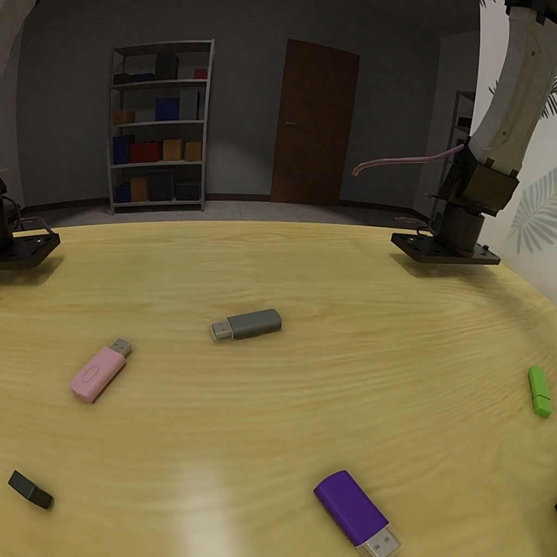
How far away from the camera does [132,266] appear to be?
263 millimetres

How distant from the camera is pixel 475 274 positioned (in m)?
0.345

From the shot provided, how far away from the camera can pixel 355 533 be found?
0.259 ft

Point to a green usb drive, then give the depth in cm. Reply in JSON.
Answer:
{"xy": [537, 385], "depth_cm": 14.6}

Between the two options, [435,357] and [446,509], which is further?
[435,357]

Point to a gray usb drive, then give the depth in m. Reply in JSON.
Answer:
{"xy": [243, 326], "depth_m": 0.194}

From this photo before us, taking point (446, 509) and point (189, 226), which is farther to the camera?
point (189, 226)

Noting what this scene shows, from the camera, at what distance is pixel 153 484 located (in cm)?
9.6

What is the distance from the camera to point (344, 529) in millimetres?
82

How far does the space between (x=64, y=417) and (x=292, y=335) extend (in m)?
0.169

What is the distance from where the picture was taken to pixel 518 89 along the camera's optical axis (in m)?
0.149

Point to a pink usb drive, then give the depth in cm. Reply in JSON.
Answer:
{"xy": [97, 373], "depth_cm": 13.6}

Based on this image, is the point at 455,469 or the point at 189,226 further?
the point at 189,226

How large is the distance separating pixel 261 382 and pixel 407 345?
12.3 cm

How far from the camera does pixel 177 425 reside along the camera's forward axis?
12.8 centimetres

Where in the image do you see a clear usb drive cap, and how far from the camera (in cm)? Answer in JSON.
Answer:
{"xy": [123, 348], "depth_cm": 15.8}

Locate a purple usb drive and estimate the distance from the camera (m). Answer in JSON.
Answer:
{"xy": [334, 497], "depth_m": 0.095}

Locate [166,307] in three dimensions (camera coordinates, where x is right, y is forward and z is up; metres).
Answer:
(-0.093, 0.215, -0.024)

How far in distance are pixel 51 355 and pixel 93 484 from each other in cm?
10.6

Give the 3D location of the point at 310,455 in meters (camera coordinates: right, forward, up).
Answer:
(0.017, 0.122, -0.092)

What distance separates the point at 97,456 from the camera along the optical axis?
0.326ft

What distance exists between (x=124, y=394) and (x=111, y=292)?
117mm
